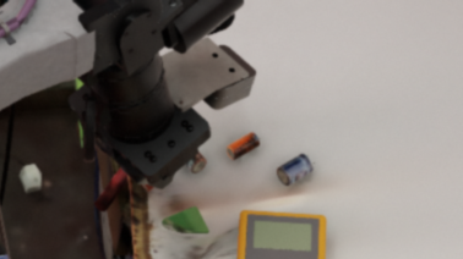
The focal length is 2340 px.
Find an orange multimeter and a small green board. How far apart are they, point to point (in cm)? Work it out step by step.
Orange multimeter: at (282, 252), depth ≈ 185.7 cm
Small green board: at (190, 216), depth ≈ 191.0 cm
Offset in the image plane ≈ 7.8 cm
Depth offset = 191.0 - 185.7 = 5.3 cm
Straight-line distance = sqrt(offset in the image plane^2 + depth offset^2) = sqrt(7.8^2 + 5.3^2) = 9.4 cm
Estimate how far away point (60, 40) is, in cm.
162.3
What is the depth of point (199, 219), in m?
1.908
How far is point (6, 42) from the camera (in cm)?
161.2
